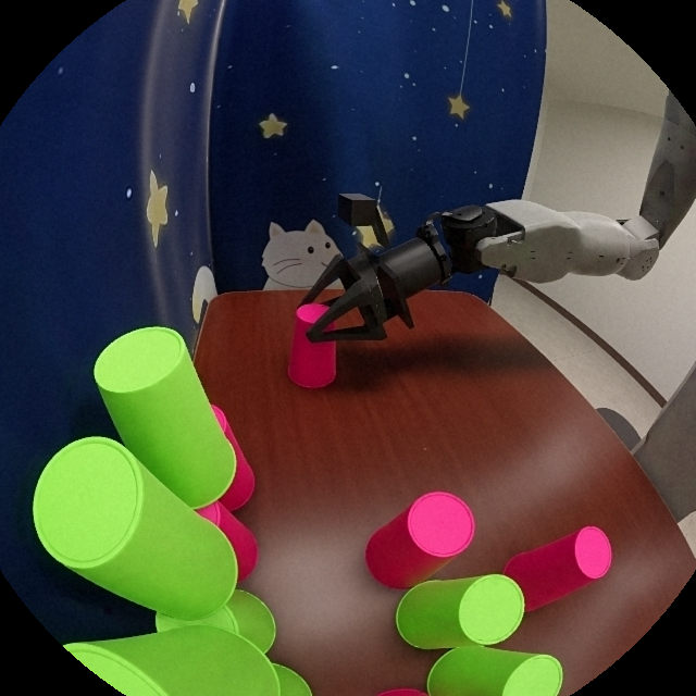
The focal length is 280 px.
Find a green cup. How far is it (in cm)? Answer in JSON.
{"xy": [492, 620], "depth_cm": 8.3}
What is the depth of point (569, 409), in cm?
34.2
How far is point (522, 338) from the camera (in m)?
0.500
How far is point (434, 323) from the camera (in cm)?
49.2
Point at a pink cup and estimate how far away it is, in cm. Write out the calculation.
Position in the image: (305, 361)
Endpoints: (291, 345), (334, 345)
Apparent span = 334 - 291 = 43 px
True span ≈ 4.8 cm
Depth = focal length * true span / apparent span = 280 * 4.8 / 43 = 31.3 cm
